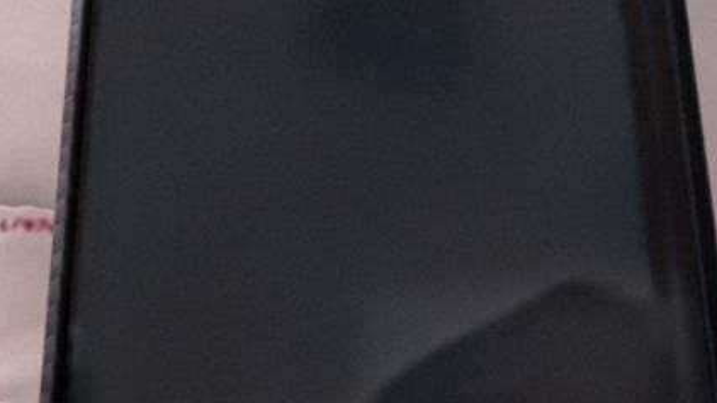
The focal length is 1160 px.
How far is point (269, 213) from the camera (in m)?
0.145
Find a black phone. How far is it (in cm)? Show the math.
Position in the image: (469, 196)
Edges: (69, 33), (687, 12)
Apparent size = sqrt((687 - 69)^2 + (33 - 12)^2) = 618 px
Actual size: about 8.2 cm
Depth = focal length * actual size / apparent size = 1160 * 8.2 / 618 = 15.4 cm
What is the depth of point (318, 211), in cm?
14.5
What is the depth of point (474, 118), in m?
0.149
